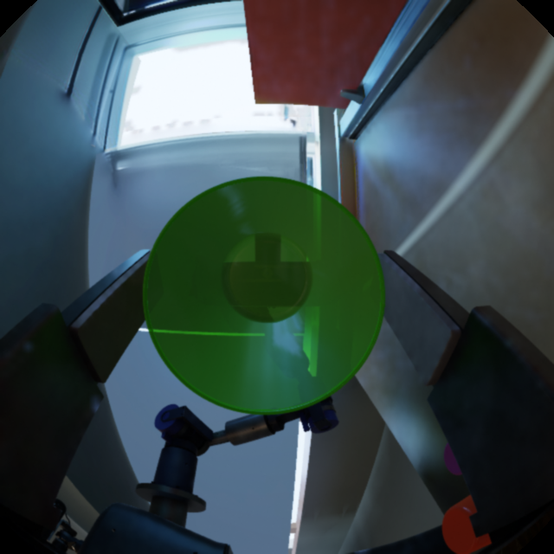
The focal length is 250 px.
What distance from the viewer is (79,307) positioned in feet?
0.158

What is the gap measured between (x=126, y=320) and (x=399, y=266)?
85mm

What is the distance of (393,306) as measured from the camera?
0.073 m

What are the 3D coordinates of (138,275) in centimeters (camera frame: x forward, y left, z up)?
(7.2, 4.4, 0.0)

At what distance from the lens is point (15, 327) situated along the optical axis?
3.0 centimetres

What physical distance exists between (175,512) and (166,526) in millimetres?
87

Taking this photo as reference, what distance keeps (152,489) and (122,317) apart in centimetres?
58.4

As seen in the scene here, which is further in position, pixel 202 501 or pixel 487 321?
pixel 202 501

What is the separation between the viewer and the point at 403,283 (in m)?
0.067

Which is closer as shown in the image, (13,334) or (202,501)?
(13,334)

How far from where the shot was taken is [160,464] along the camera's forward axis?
1.505ft

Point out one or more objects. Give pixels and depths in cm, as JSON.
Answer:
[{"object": "green plastic cup", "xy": [218, 299], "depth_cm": 14.4}]

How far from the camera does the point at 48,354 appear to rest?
34mm

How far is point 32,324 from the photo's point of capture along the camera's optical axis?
0.032 meters

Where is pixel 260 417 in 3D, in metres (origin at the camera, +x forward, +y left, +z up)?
(0.592, 0.042, -0.370)

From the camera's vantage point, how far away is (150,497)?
1.269ft

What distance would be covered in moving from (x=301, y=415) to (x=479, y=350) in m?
0.651

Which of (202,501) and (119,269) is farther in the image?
(202,501)
